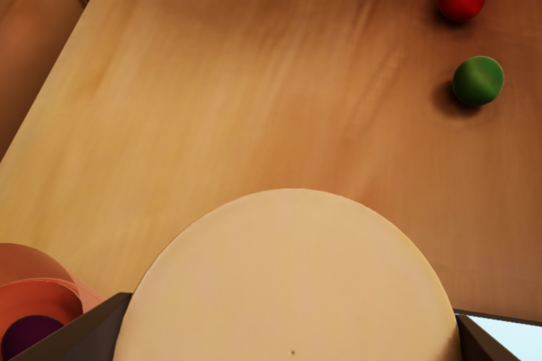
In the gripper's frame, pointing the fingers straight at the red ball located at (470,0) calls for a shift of 0.099 m to the right and 0.047 m up.
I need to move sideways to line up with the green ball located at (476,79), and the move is 0.092 m to the right.
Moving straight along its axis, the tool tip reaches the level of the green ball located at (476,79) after 0.165 m.
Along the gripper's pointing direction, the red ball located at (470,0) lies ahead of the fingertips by 0.214 m.
